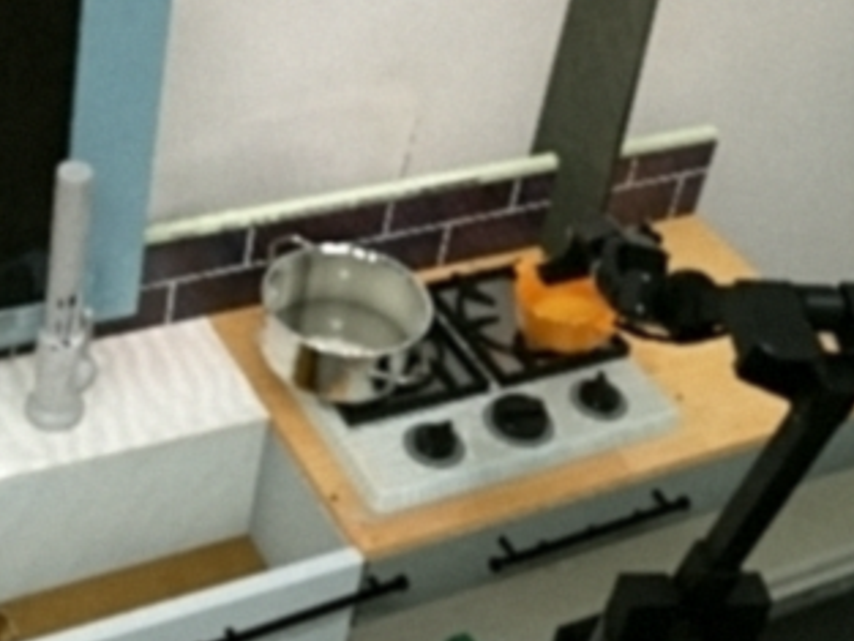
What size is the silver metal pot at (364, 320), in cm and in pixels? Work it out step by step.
True size ≈ 13.4 cm
Edges: (265, 316), (427, 325)
Apparent size = √((427 − 265)² + (325 − 316)²) = 162 px
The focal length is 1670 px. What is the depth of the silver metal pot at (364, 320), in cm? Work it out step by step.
Depth = focal length × true size ÷ apparent size = 1670 × 13.4 ÷ 162 = 138.1 cm
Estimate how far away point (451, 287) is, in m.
1.537
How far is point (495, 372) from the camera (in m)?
1.436
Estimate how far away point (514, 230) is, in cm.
161.8
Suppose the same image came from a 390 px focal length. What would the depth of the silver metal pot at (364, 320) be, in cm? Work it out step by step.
Depth = focal length × true size ÷ apparent size = 390 × 13.4 ÷ 162 = 32.3 cm
